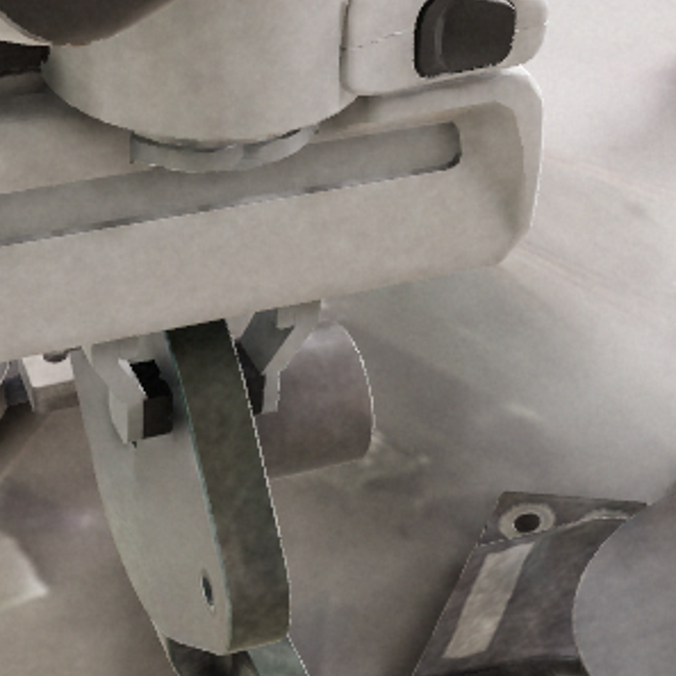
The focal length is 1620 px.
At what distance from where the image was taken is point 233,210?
434 mm

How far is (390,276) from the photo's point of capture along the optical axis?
1.548ft

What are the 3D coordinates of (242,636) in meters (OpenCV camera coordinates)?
(-0.028, 0.087, 0.472)

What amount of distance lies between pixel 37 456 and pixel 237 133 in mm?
348

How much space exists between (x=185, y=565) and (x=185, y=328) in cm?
7.7

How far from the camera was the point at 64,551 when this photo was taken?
663 mm

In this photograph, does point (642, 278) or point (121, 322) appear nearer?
point (121, 322)

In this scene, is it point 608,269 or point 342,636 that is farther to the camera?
point 608,269

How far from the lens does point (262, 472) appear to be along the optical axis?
471 mm

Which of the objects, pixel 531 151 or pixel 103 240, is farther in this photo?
pixel 531 151

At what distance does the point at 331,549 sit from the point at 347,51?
1.052 feet

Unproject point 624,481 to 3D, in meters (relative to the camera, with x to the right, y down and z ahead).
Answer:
(0.124, 0.062, 0.710)

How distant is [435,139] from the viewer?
45.3cm

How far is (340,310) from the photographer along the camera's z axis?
2.592 feet

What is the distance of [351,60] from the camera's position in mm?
394

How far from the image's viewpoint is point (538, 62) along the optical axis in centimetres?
97.8
